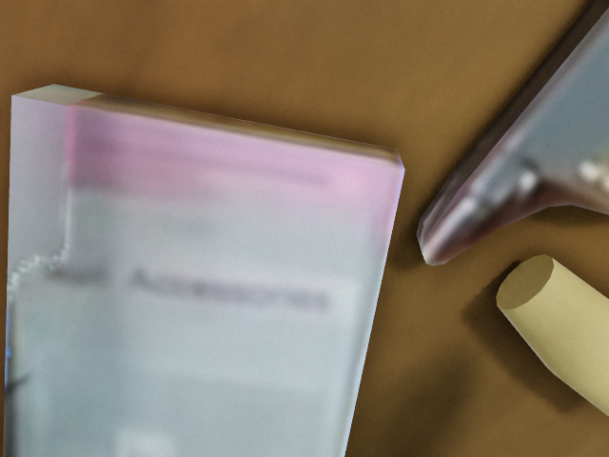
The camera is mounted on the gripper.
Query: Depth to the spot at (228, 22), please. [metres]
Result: 0.14 metres from the camera.
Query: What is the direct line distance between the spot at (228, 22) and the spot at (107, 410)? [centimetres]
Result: It comes to 8 centimetres.
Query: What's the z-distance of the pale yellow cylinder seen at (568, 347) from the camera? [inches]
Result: Estimated at 5 inches.
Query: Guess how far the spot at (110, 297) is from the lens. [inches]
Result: Its depth is about 5 inches.
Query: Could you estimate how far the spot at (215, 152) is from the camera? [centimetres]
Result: About 12 centimetres.
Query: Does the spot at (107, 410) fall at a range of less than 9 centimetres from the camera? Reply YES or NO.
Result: NO
